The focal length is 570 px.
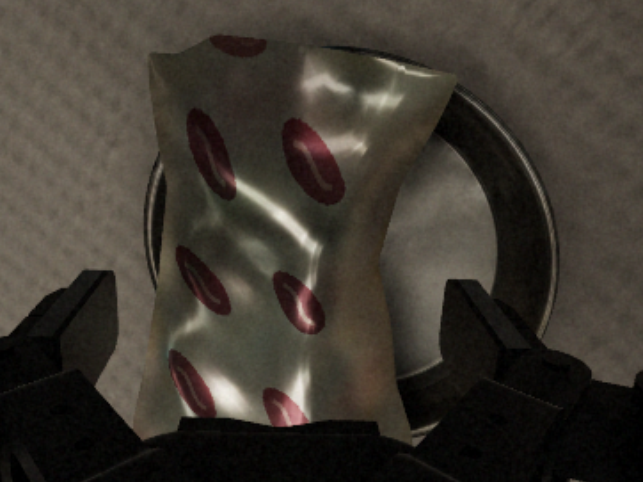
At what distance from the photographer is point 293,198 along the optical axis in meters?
0.151

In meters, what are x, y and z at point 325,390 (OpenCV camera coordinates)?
(0.001, 0.045, 0.177)

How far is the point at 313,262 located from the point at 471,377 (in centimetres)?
5.0

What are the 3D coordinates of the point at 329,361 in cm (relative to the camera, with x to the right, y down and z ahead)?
(0.2, 3.6, 17.4)

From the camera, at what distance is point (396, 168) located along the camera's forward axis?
0.162m

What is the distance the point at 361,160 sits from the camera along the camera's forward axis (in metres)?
0.151

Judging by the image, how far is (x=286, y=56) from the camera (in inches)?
6.19

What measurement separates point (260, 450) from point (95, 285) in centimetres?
6.8

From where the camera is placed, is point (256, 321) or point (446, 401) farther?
point (446, 401)

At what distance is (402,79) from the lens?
154mm

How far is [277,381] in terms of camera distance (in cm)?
17.3

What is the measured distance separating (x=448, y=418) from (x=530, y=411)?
0.013m

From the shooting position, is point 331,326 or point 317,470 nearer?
point 317,470

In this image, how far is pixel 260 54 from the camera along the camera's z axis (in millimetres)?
159

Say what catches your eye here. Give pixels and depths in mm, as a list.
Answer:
- shiny packet (299, 146): 152 mm

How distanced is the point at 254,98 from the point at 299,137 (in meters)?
0.018

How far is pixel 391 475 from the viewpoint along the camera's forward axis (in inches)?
2.68

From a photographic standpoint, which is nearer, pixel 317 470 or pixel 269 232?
pixel 317 470
